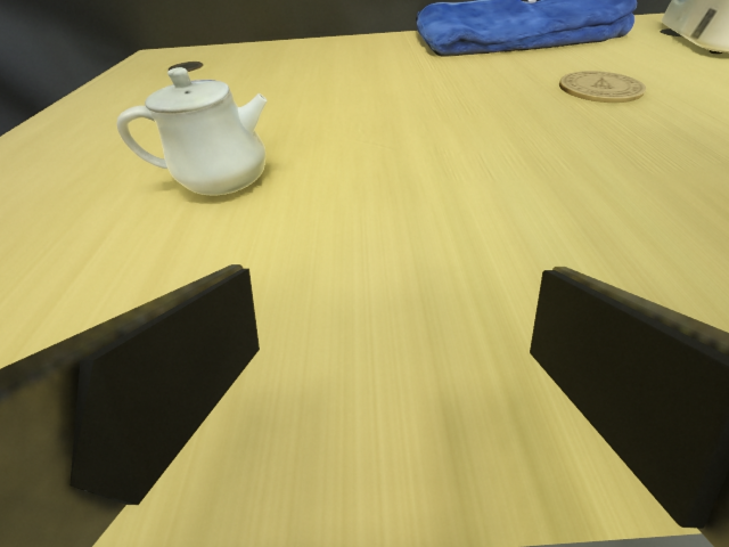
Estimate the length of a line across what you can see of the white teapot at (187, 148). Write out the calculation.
Physical size ≈ 10.3 cm
Opposite edges: (139, 157), (259, 137)
Size in the image = sqrt((259 - 139)^2 + (157 - 137)^2) = 122 px
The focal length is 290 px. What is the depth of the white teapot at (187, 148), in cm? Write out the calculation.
Depth = focal length * physical size / size in the image = 290 * 10.3 / 122 = 24.5 cm
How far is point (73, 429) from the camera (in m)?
0.04
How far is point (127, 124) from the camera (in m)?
0.24
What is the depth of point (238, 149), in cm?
24.7
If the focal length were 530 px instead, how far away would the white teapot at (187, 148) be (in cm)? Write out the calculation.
Depth = focal length * physical size / size in the image = 530 * 10.3 / 122 = 44.7 cm
